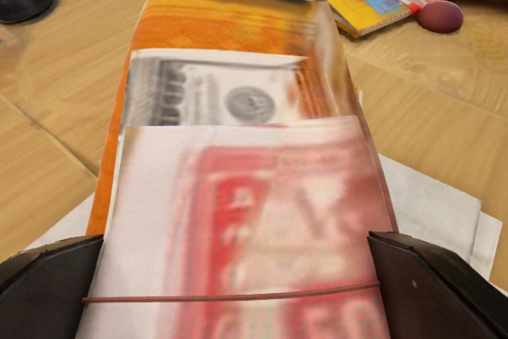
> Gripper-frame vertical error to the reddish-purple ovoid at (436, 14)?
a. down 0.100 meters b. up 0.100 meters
b
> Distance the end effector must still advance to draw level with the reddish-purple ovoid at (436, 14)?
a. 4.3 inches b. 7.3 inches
b
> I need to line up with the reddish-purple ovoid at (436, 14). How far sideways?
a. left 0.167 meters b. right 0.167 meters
b
